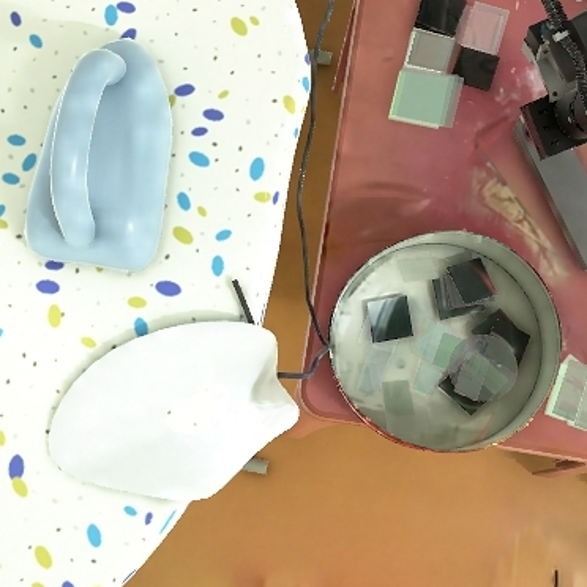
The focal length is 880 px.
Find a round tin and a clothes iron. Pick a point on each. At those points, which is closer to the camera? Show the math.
Round tin: at (436, 420), depth: about 107.7 cm
Clothes iron: at (95, 172), depth: about 78.6 cm
Compare the depths: 78.6 < 107.7
Closer: clothes iron
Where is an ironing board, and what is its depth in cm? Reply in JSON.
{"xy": [27, 393], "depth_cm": 81.6}
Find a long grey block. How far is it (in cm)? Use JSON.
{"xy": [565, 182], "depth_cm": 111.0}
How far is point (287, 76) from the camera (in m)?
0.86
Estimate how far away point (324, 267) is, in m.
1.14
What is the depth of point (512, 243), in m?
1.12
